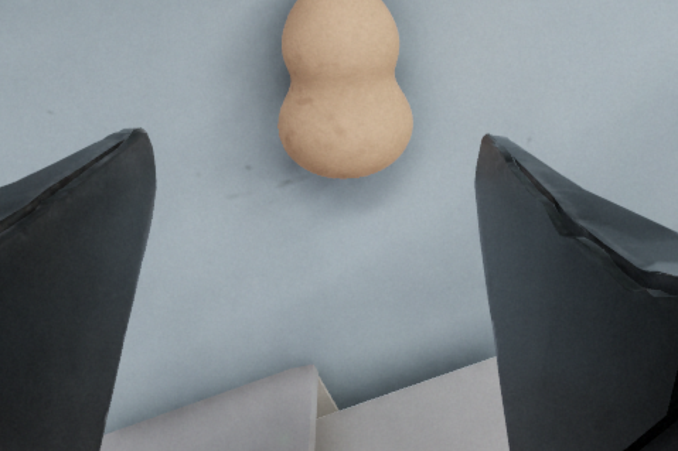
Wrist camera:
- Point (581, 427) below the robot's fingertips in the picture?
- yes
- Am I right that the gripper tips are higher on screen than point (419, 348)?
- yes
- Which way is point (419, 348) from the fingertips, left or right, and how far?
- 2 cm right
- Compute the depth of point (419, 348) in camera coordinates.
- about 29 cm
